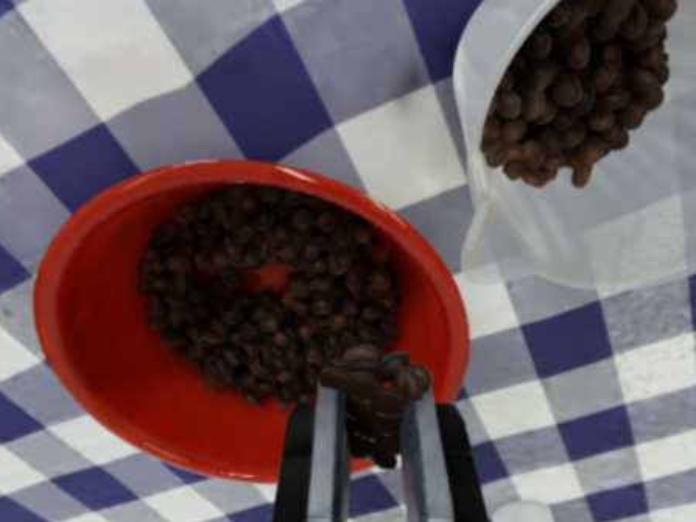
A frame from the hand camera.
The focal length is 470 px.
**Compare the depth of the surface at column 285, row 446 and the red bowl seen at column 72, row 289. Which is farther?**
The red bowl seen at column 72, row 289

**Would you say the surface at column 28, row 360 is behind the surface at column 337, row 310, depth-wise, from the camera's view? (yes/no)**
Yes

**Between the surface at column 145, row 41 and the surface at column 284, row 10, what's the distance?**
0.052 m

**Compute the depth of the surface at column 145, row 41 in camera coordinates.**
0.174 m

